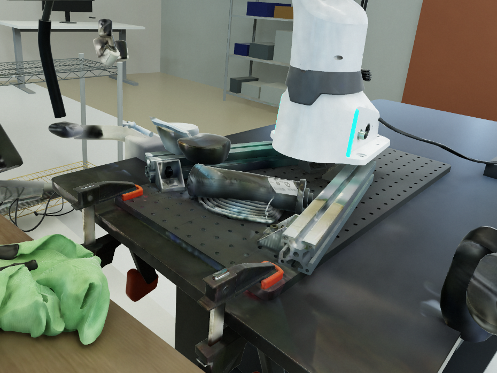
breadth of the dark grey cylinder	3 inches
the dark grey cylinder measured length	7 inches
